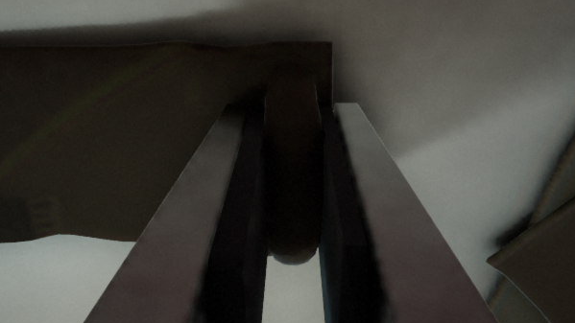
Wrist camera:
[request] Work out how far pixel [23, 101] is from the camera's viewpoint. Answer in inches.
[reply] Roughly 3.1 inches.
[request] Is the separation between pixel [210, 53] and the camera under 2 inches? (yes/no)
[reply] No.
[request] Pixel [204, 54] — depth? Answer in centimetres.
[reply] Roughly 7.1 centimetres.
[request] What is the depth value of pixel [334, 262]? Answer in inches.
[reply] Roughly 1.8 inches.
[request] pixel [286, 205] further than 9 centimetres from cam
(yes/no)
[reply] No.
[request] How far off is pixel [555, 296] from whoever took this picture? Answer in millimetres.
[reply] Roughly 100 millimetres.
